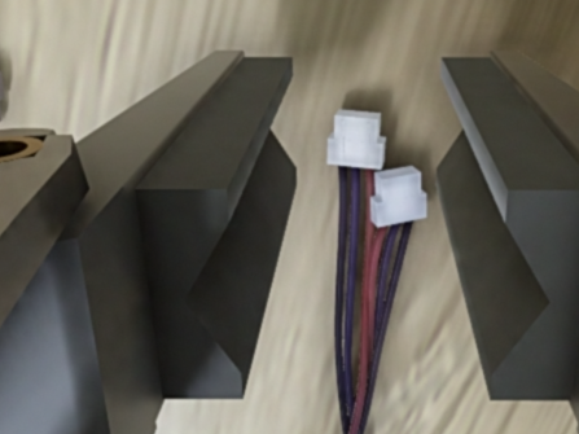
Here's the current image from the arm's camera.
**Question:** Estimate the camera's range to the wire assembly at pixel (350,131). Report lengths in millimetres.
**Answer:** 125 mm

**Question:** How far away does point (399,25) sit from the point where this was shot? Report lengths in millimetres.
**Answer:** 121 mm

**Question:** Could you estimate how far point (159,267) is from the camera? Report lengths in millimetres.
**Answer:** 62 mm

